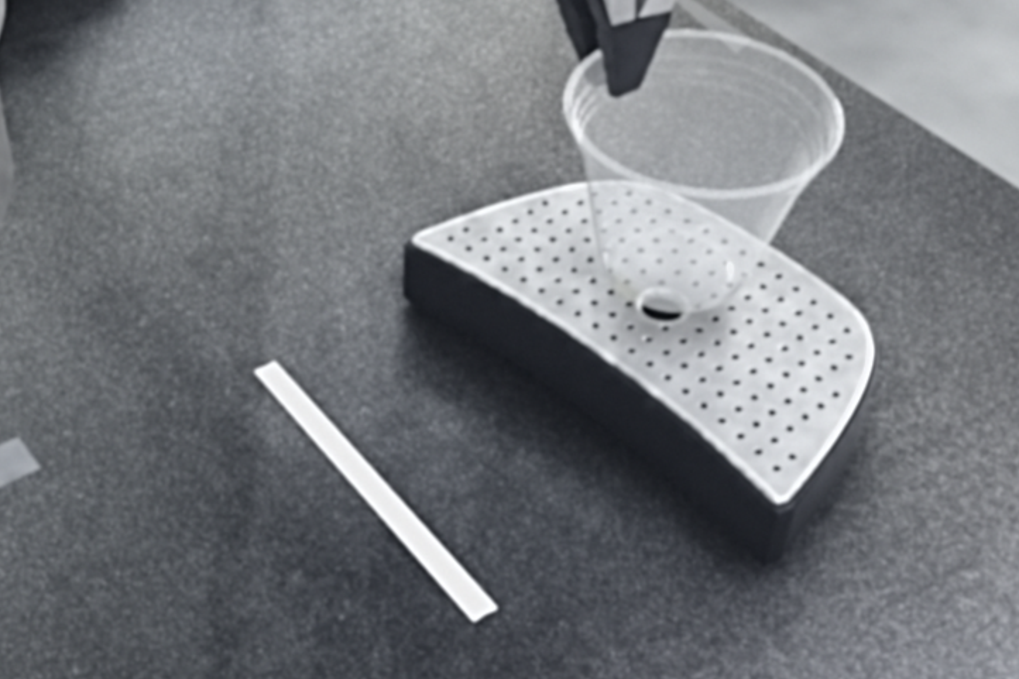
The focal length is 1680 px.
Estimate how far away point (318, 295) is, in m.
0.703
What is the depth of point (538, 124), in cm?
78.2
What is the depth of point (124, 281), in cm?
71.2
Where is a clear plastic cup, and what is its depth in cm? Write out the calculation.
Location: (761, 117)
Edges: (588, 194), (842, 132)
Size in the image = √((842 - 588)² + (194 - 132)²) = 261 px
Actual size ≈ 8.9 cm
Depth = focal length · actual size / size in the image = 1680 · 8.9 / 261 = 57.3 cm
